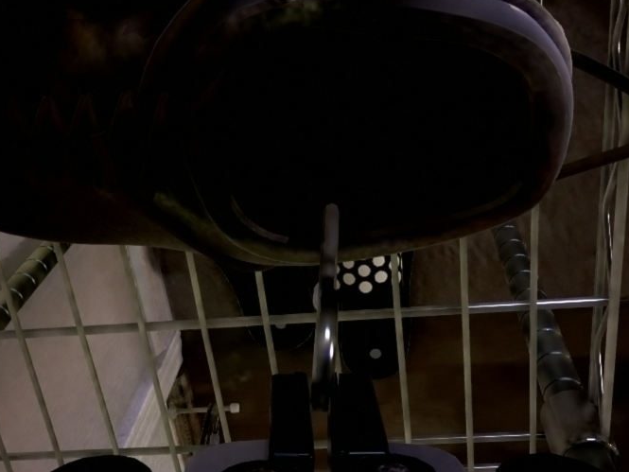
How far is the shoe rack at pixel (570, 435) beyond the metal rod at pixel (328, 317) as seen from the camera? Answer in inches. Number only.
Answer: 9.2
From where this photo was taken, how far away is the point at (345, 71)? Answer in inches. Number only.
Answer: 10.4
From where the camera sits, does the point at (216, 211) lie nearer than the point at (276, 445)?
Answer: No.
How far is the point at (383, 65) from where the picture was taken? Answer in inches. Number only.
Answer: 10.3
What distance is the point at (117, 35) from the camera at? Answer in inches. Number only.
Answer: 8.6
Checking: how far is the point at (350, 431) from my camera right now? Answer in inches. Number only.
Answer: 4.5
distance from camera to the point at (45, 463)? Answer in inches. Number only.
Answer: 26.9
Report the point-to-point distance between the metal rod at pixel (328, 317) and the point at (383, 65). Answer in inches. Number only.
Answer: 6.0
